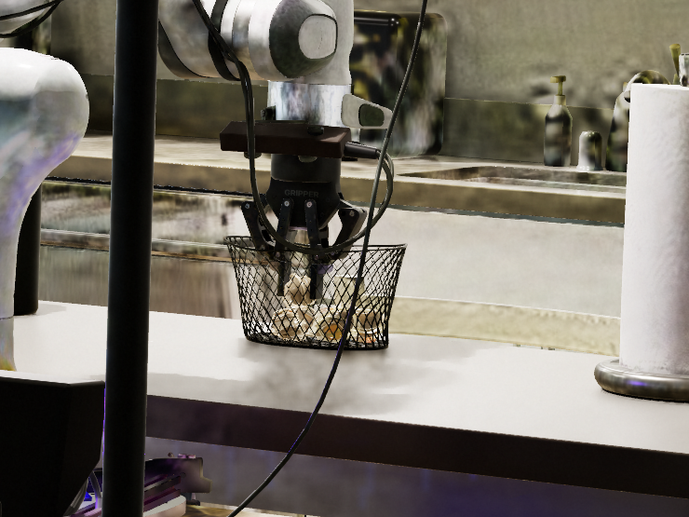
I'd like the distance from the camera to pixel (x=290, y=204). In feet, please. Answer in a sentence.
It's roughly 13.4 ft from the lens.
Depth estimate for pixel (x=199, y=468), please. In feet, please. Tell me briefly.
Depth: 11.8 ft.
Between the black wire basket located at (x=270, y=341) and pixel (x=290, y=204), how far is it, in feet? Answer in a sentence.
My estimate is 0.5 ft.
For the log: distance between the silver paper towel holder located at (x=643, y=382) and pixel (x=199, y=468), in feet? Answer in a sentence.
I'd say 1.5 ft.
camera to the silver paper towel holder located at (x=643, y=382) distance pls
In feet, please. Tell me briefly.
Maybe 12.4 ft.
